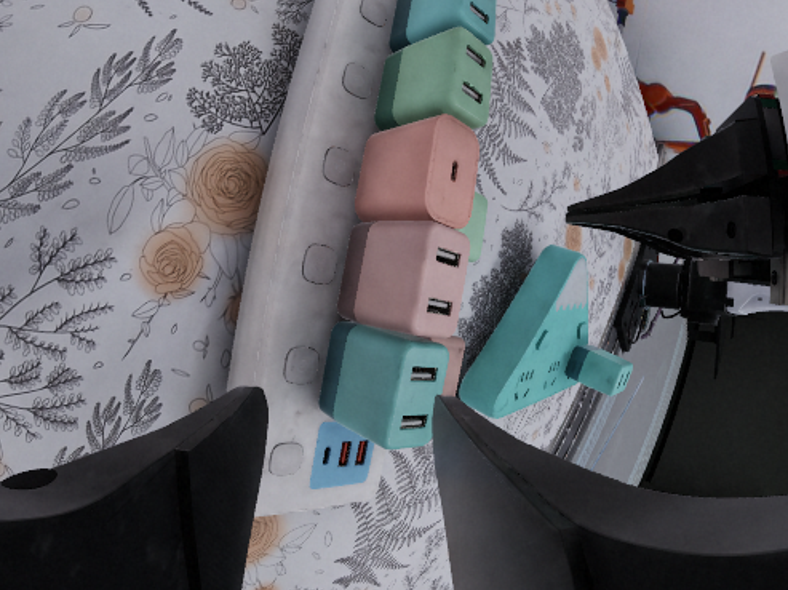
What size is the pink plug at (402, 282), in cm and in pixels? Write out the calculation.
Physical size ≈ 4.0 cm
Edges: (394, 330), (414, 220)
Size in pixels = √((414 - 394)² + (330 - 220)²) = 112 px
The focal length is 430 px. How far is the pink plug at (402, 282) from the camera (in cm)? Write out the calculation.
Depth = focal length × physical size / size in pixels = 430 × 4.0 / 112 = 15.4 cm
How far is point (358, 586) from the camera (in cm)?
24.1
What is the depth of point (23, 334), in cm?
12.6
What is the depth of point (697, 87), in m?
0.501
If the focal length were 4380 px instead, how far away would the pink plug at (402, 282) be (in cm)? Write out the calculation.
Depth = focal length × physical size / size in pixels = 4380 × 4.0 / 112 = 156.4 cm
